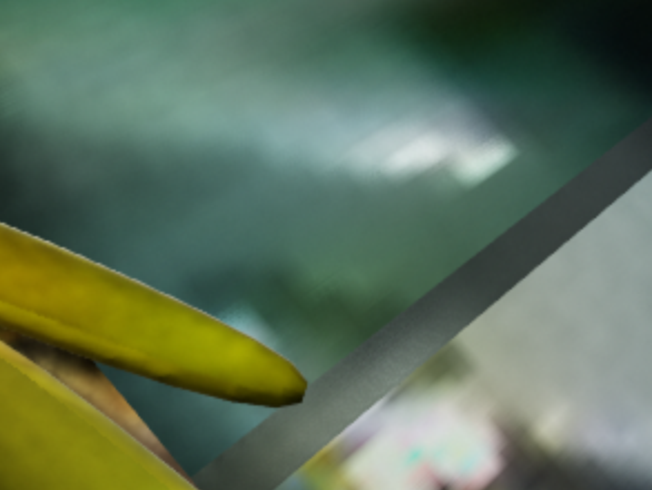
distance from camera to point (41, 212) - 46.9cm
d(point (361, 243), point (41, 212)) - 19.2cm
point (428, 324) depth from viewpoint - 48.6cm
